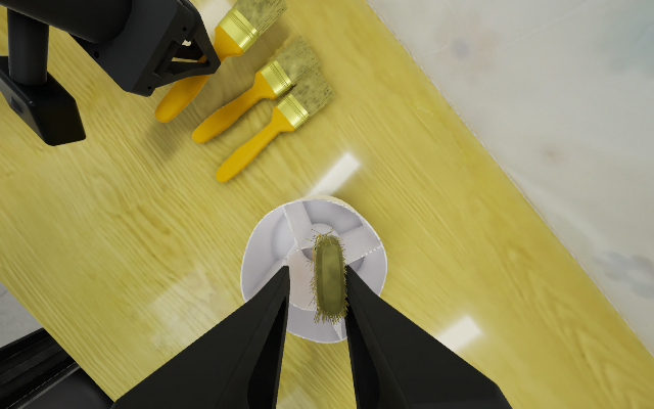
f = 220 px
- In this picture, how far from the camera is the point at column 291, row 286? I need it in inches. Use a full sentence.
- In camera coordinates, the point at column 291, row 286 has a depth of 7.4 in.
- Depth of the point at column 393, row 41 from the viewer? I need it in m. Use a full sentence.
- The range from the camera to the point at column 393, row 41 is 0.263 m.
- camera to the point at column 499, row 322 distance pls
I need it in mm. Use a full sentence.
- From the viewpoint of this photo, the point at column 499, row 322 is 285 mm away.
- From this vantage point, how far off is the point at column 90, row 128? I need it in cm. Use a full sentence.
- The point at column 90, row 128 lies at roughly 27.9 cm from the camera.
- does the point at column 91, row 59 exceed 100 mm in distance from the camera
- Yes.
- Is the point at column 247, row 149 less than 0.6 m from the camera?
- Yes.
